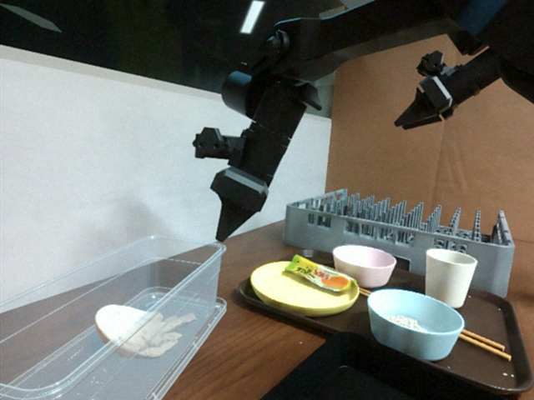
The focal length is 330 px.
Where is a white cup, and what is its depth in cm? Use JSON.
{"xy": [442, 278], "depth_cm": 54.8}
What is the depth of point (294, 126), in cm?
41.2
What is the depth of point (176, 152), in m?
0.692
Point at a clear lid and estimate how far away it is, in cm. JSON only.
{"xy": [183, 360], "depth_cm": 37.6}
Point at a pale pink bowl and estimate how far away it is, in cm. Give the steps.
Location: (374, 275)
Edge pixels: (335, 266), (393, 266)
Size in the image = 393 - 335 = 58 px
Real size ~ 10.6 cm
Distance from the camera = focal length * real size / size in the image = 330 * 10.6 / 58 = 60.3 cm
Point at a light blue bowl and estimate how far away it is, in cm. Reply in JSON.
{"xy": [450, 320], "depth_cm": 45.5}
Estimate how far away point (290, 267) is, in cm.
64.5
